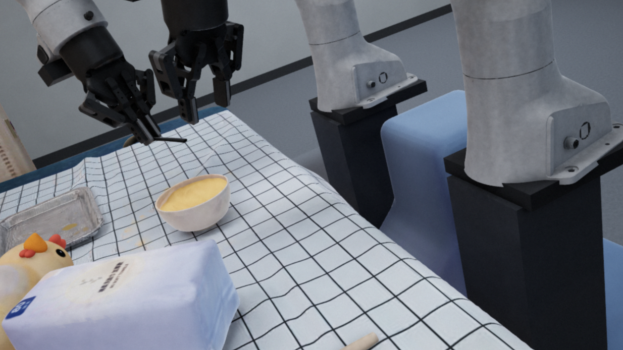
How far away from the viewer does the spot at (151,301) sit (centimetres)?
About 51.0 centimeters
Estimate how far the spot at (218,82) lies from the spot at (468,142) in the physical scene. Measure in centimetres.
About 34.2 centimeters
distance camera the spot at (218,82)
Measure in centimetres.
About 70.8 centimeters
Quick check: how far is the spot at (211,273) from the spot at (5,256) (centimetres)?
About 32.1 centimeters
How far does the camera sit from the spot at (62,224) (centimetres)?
About 100.3 centimeters
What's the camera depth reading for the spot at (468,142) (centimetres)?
About 73.3 centimeters
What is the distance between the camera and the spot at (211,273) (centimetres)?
About 55.3 centimeters
